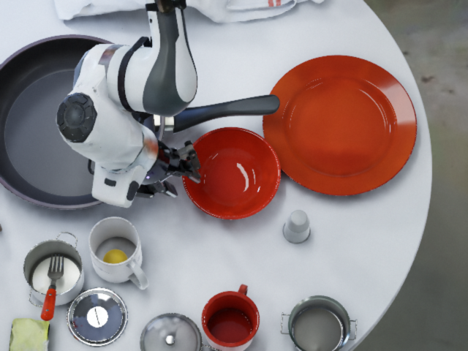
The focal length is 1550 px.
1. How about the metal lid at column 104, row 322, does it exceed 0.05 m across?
Yes
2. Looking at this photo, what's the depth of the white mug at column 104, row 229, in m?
2.51 m
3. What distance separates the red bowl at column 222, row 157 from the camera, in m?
2.60 m
